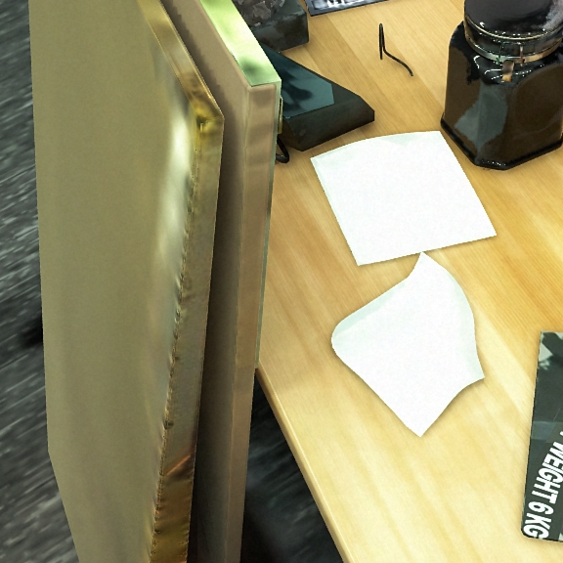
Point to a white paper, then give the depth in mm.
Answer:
(394, 195), 1108 mm

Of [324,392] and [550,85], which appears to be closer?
[324,392]

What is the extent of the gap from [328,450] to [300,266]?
22.7 centimetres

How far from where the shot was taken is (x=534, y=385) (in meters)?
0.94

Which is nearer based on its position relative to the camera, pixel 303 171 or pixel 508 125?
pixel 508 125

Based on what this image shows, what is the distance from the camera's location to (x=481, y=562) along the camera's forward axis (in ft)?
2.75

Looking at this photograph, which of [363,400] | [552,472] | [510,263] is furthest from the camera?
[510,263]

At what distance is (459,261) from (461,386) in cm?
16.3

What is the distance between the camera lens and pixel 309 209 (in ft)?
3.65

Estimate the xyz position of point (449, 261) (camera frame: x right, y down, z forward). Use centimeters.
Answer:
(17.9, -2.1, 104.6)

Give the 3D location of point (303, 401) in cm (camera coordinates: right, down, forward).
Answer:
(2.1, 11.7, 95.5)

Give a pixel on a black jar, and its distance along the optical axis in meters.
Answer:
(530,66), 1.027 meters

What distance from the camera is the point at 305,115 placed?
3.668 ft

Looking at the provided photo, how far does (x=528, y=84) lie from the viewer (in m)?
1.04

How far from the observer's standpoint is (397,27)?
51.07 inches

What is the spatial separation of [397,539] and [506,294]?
294 millimetres

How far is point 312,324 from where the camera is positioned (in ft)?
3.32

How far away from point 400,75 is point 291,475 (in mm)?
1011

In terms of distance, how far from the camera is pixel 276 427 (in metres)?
2.07

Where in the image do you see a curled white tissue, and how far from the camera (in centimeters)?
[438,346], 97.2 centimeters
